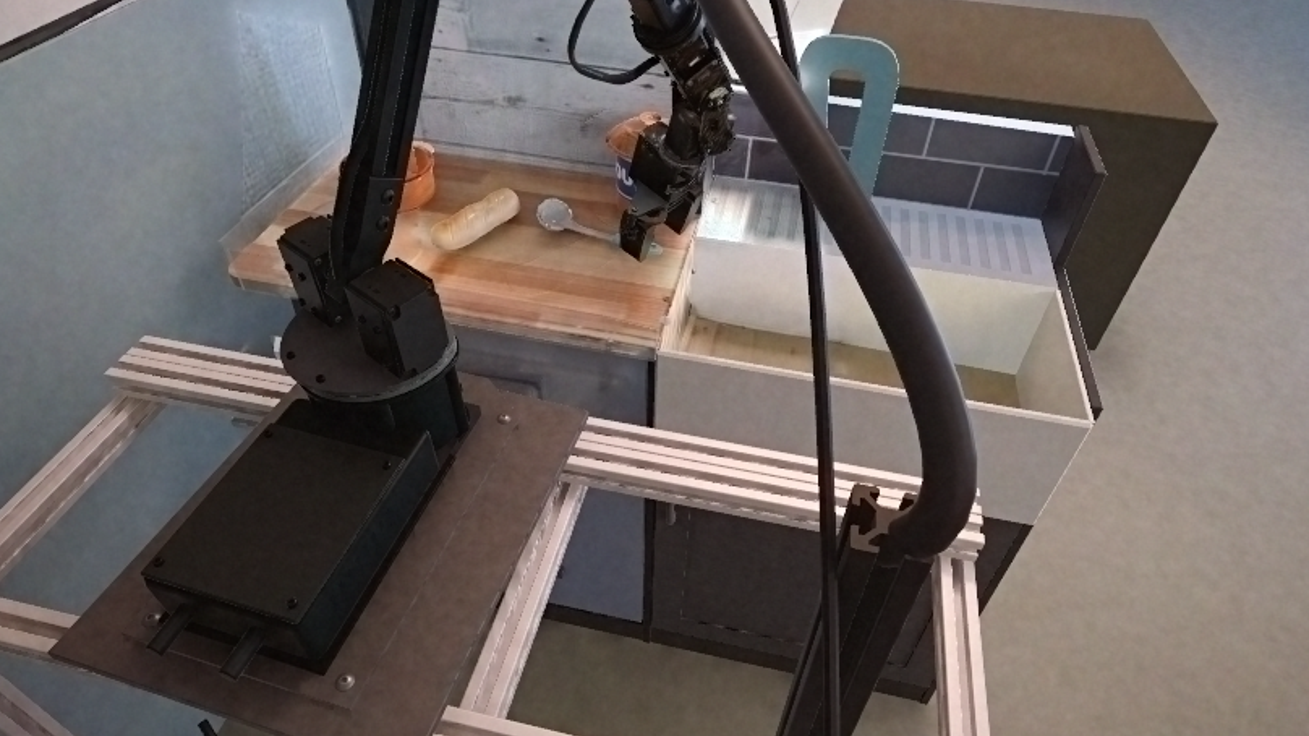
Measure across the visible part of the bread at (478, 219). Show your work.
Real span: about 9.7 cm
Endpoints: (433, 244), (518, 197)
Span in the image = sqrt((518 - 433)^2 + (244 - 197)^2) = 97 px
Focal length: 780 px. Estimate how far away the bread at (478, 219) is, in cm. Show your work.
Distance from the camera = focal length * real span / span in the image = 780 * 9.7 / 97 = 78.0 cm
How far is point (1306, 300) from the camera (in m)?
1.586
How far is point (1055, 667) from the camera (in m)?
0.999
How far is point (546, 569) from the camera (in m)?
0.445
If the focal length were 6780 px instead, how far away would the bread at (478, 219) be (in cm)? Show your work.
Distance from the camera = focal length * real span / span in the image = 6780 * 9.7 / 97 = 678.0 cm
